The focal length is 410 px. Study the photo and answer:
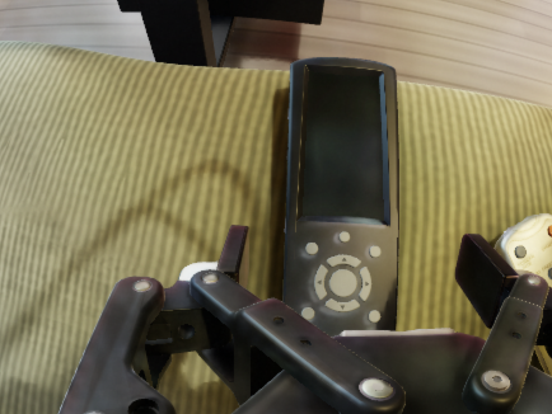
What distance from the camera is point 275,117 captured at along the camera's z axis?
23.9 centimetres

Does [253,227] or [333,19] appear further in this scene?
[333,19]

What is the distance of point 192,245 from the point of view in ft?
0.709

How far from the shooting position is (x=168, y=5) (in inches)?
19.77

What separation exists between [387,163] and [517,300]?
0.120 m

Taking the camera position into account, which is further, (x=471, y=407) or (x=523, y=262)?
(x=523, y=262)

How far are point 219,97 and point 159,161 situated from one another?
0.055m

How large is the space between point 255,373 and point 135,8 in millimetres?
871

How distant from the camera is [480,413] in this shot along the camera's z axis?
0.218ft

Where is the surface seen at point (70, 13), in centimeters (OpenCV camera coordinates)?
(-59.3, -54.3, 97.3)

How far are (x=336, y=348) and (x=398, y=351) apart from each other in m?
0.019

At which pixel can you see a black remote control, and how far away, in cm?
(332, 216), 19.8 cm

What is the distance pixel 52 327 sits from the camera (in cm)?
20.1

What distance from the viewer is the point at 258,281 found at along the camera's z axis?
0.212 m

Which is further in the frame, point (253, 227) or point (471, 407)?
point (253, 227)

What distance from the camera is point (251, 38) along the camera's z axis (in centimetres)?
92.3

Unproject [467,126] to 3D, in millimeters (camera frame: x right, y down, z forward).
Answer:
(124, -52, 241)

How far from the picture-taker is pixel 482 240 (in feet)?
0.470
